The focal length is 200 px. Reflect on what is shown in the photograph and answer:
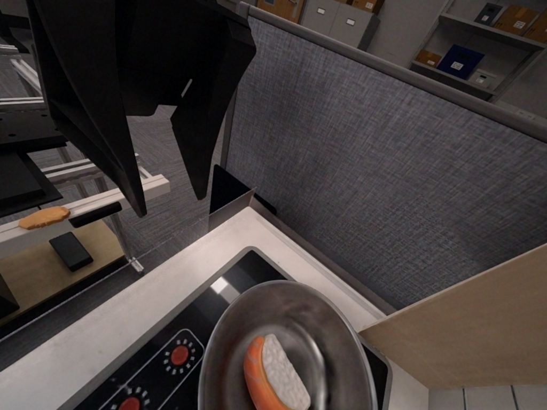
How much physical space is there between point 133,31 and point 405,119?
23.6cm

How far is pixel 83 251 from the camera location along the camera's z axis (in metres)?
0.657

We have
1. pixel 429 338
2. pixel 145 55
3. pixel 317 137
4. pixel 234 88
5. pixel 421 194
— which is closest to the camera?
pixel 145 55

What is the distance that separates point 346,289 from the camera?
0.244 m

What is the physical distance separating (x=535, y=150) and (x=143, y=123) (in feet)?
6.183

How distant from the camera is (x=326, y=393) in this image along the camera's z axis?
16.1 cm

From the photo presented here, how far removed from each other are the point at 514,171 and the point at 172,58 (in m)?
0.293

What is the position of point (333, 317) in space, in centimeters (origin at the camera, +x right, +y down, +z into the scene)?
(5.1, 9.7, 16.9)

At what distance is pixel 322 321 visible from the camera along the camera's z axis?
7.00 inches

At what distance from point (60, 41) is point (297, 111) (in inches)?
9.39

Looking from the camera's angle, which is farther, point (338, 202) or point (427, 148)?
point (338, 202)

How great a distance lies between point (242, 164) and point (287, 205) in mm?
119

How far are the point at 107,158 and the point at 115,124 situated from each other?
48mm

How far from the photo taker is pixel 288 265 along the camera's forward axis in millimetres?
244

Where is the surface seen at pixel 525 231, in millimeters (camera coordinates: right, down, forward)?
(247, 26, 192)

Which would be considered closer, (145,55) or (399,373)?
(145,55)

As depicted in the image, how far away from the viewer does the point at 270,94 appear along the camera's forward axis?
0.929 ft

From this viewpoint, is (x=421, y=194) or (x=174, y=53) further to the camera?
(x=421, y=194)

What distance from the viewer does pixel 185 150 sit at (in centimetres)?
16.8

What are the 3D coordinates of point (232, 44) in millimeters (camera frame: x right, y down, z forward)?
(-23, -89, 108)

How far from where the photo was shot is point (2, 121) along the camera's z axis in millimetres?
239

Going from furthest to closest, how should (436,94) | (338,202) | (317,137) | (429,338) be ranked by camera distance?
1. (338,202)
2. (317,137)
3. (436,94)
4. (429,338)

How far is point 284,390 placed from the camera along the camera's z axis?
13.4 centimetres
